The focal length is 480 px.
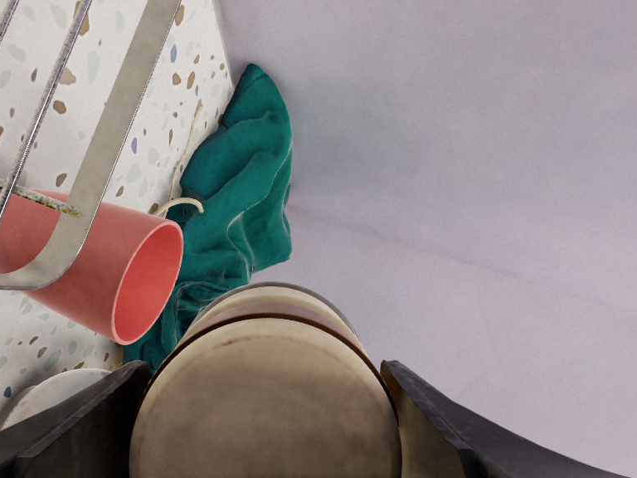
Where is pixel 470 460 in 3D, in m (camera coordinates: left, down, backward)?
(-0.024, 0.035, -0.079)

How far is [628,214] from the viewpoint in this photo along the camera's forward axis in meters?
0.623

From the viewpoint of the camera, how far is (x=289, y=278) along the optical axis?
0.928m

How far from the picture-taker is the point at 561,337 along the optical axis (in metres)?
0.902

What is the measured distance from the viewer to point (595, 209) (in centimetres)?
63.6

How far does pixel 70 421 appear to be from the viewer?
0.093 meters

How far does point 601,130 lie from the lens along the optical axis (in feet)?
1.655

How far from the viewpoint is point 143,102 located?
1.325ft

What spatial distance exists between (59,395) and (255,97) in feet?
1.283

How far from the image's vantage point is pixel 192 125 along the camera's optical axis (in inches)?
20.00

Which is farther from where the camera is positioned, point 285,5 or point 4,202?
point 285,5

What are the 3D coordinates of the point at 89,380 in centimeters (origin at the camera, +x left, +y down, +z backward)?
(17.4, 10.8, -35.5)

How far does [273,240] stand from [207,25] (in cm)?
31.0

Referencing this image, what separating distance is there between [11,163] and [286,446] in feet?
0.873

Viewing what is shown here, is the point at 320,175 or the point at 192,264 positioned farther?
the point at 320,175

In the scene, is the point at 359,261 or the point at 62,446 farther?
the point at 359,261

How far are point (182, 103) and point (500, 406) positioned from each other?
0.733 m
